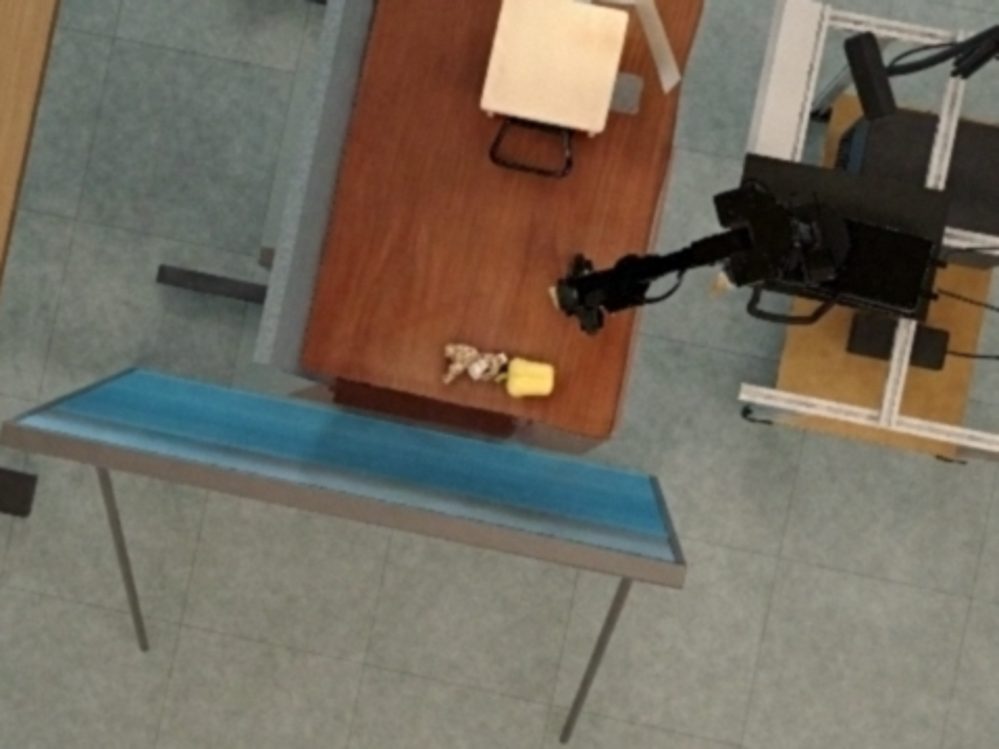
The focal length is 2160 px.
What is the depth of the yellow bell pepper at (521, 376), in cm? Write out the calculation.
True size ≈ 6.8 cm
Endpoints: (497, 376), (553, 376)
Size in the image = 553 − 497 = 56 px
Depth = focal length × true size / size in the image = 2160 × 6.8 / 56 = 262.3 cm
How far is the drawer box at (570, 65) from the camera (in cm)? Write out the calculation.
True size ≈ 15.3 cm
Endpoints: (491, 50), (616, 75)
Size in the image = √((616 − 491)² + (75 − 50)²) = 127 px
Depth = focal length × true size / size in the image = 2160 × 15.3 / 127 = 260.2 cm
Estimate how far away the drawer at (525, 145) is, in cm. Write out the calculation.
True size ≈ 9.6 cm
Endpoints: (495, 139), (572, 155)
Size in the image = √((572 − 495)² + (155 − 139)²) = 79 px
Depth = focal length × true size / size in the image = 2160 × 9.6 / 79 = 262.5 cm
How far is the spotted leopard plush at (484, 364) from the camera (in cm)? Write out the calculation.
True size ≈ 6.4 cm
Endpoints: (453, 364), (505, 364)
Size in the image = 505 − 453 = 52 px
Depth = focal length × true size / size in the image = 2160 × 6.4 / 52 = 265.8 cm
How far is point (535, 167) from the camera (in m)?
2.709
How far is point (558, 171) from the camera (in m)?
2.670
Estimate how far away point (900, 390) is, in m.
2.659
